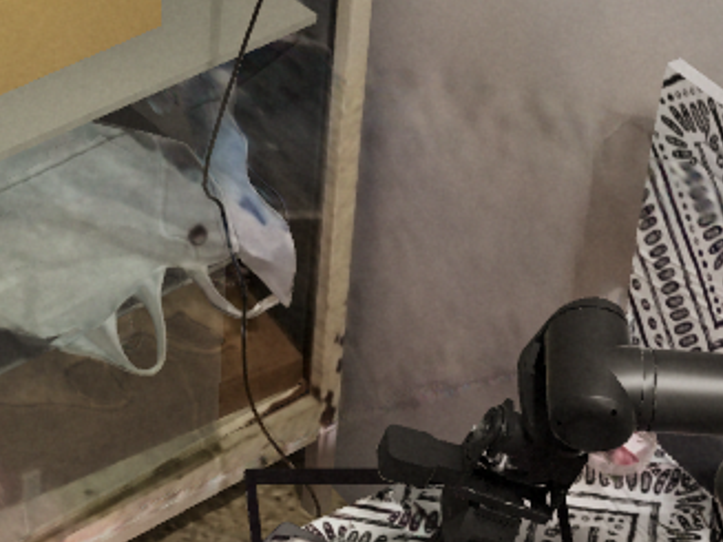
The estimated distance from the surface at (418, 366) to the surface at (525, 381) is 1.1m.
From the viewpoint of this photo, the surface at (372, 355) is 3.5m away.
Of the surface at (525, 381) and the surface at (522, 87), the more remote from the camera is the surface at (522, 87).
Seen from the camera, the surface at (494, 133) lies at a depth of 3.0m.
